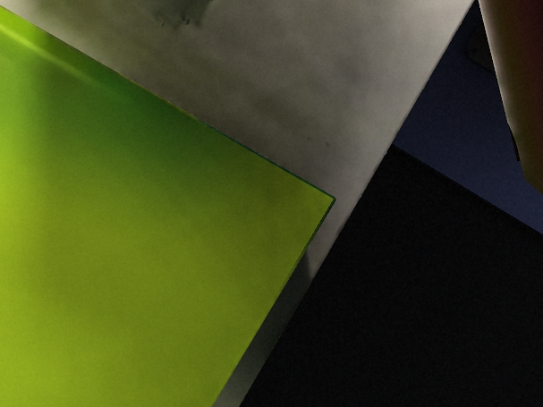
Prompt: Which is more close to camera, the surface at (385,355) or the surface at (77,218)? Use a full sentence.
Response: Weighing the surface at (385,355) against the surface at (77,218) for camera distance, the nearer is the surface at (77,218).

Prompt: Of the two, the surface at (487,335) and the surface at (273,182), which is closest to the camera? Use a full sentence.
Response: In the depth comparison of the surface at (487,335) and the surface at (273,182), the closer one is the surface at (273,182).

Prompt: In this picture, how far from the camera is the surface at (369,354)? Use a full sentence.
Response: The scene depth at the surface at (369,354) is 1.24 m.

